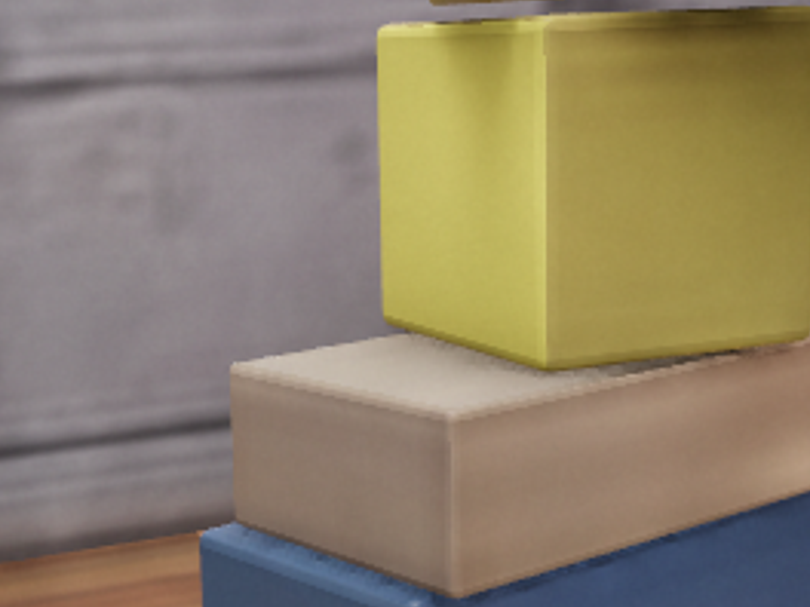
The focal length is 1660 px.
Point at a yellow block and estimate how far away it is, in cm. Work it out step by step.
Pixel: (547, 121)
Opposite edges: (596, 12), (604, 364)
Apparent size = sqrt((604 - 596)^2 + (364 - 12)^2) = 352 px
True size: about 2.8 cm
Distance from the camera = focal length * true size / apparent size = 1660 * 2.8 / 352 = 13.2 cm
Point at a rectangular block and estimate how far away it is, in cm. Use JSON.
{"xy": [428, 436], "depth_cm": 12.7}
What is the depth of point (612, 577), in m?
0.141
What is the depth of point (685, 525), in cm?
14.2
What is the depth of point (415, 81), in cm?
14.9
